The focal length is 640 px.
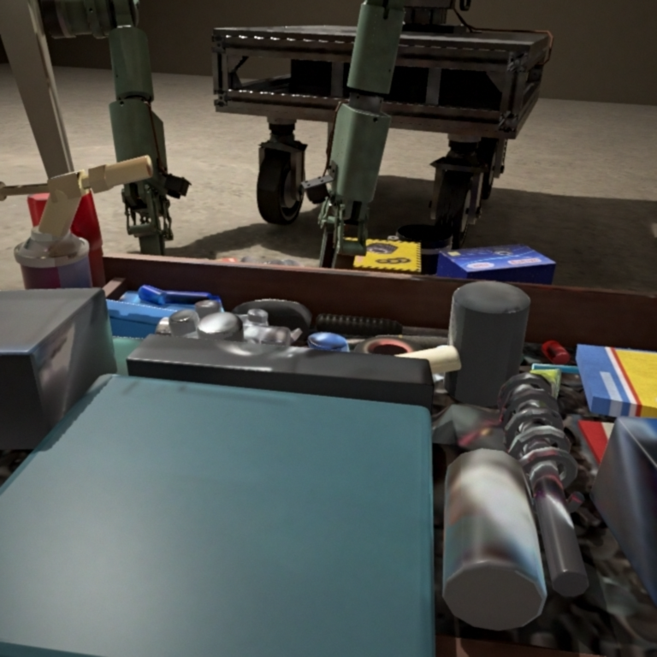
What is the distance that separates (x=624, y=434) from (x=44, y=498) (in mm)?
329

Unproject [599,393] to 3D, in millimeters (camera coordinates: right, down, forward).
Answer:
(206, 49, 484)

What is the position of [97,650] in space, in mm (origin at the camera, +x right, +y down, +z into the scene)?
(-98, 136, 268)

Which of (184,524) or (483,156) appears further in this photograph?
(483,156)

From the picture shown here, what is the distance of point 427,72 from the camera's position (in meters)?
1.245

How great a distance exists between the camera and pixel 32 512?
0.338 metres

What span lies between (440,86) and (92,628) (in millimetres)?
1189

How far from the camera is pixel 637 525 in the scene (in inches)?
13.75

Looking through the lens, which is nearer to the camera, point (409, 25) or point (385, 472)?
point (385, 472)

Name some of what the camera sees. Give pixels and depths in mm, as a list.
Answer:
- grey-white cylinder (478, 544): 306 mm
- shock absorber (534, 440): 410 mm

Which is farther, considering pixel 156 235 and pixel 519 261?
pixel 519 261

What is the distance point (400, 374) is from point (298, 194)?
0.846 m

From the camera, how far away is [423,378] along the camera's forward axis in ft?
1.508

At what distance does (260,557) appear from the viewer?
1.038 ft

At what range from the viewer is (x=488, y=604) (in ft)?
1.000

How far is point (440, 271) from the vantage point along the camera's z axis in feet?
3.219

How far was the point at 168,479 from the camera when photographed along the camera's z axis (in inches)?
14.40

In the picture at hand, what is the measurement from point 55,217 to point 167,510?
38.6 centimetres
